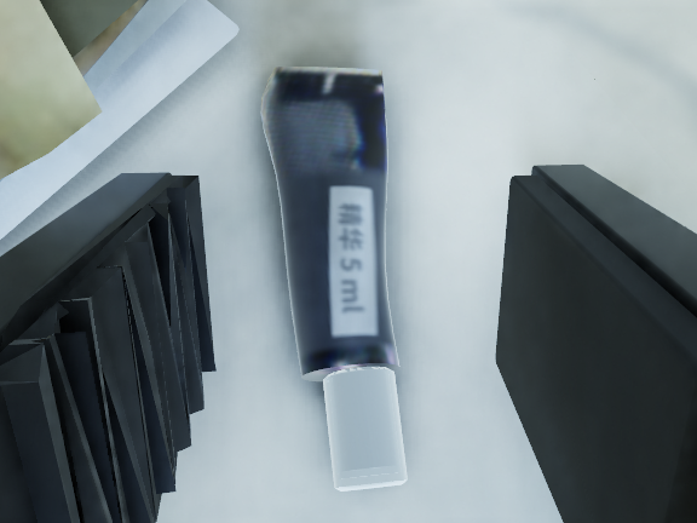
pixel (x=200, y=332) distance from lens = 8.3 centimeters
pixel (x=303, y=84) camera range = 13.3 centimeters
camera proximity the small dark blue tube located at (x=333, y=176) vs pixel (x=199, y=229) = Pixel (x=199, y=229)
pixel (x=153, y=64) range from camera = 12.8 centimeters
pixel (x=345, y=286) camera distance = 11.0 centimeters
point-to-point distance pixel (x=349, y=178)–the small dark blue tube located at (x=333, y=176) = 0.3 centimeters
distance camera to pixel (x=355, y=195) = 11.9 centimeters
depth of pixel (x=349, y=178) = 12.1 centimeters
